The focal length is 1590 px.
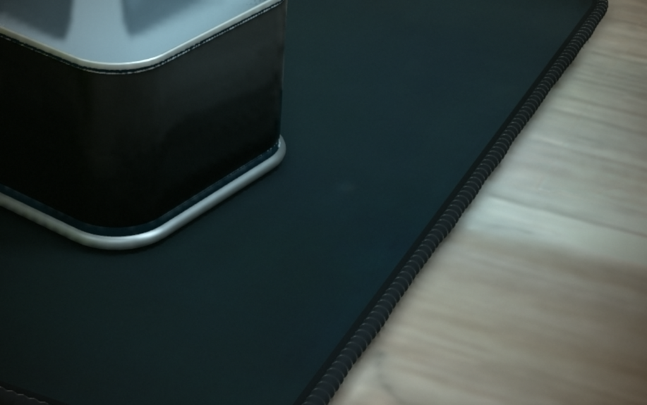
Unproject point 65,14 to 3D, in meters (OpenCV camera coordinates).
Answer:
(-0.061, -0.044, 0.375)

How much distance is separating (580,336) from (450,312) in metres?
0.026

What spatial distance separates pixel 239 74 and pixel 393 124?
58 millimetres

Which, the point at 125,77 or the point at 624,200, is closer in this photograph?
the point at 125,77

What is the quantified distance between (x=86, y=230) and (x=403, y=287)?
0.065 meters

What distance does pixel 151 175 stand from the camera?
0.318 metres

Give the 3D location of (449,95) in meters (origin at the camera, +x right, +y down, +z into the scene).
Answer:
(0.031, -0.026, 0.392)

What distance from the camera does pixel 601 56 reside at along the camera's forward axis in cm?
42.4

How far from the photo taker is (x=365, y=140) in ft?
1.212

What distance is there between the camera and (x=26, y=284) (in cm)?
31.2

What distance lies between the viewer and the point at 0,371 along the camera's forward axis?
288mm

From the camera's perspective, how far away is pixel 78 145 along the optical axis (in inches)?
12.31

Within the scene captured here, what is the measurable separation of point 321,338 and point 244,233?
3.9 cm

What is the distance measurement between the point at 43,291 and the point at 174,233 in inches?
1.30

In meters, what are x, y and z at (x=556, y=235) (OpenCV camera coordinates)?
(0.051, 0.007, 0.346)

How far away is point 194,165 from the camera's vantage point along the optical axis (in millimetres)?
329

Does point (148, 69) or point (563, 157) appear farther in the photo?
point (563, 157)

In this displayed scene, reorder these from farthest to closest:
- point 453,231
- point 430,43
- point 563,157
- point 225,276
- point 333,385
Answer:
point 430,43
point 563,157
point 453,231
point 225,276
point 333,385

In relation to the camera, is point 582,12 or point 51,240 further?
point 582,12

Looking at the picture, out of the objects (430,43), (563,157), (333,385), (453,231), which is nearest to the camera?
(333,385)

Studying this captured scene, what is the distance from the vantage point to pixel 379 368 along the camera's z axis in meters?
0.302

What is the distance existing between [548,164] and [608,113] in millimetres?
33

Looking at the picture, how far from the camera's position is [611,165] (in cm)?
37.4
